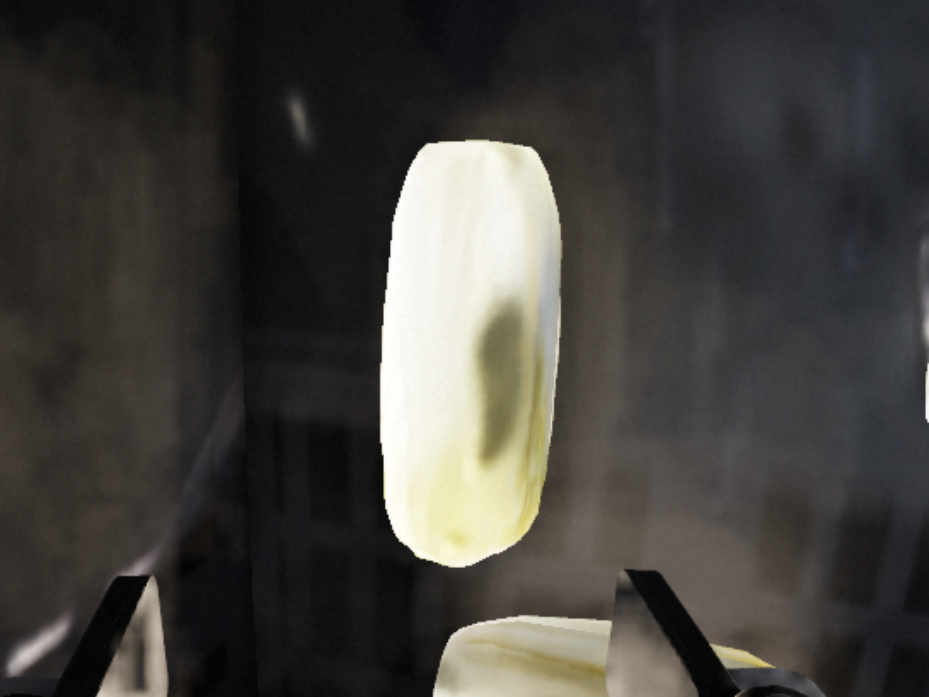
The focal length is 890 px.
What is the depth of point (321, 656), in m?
0.317
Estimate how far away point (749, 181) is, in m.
0.213
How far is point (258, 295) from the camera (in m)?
0.285
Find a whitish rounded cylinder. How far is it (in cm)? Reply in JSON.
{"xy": [462, 246], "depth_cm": 20.8}
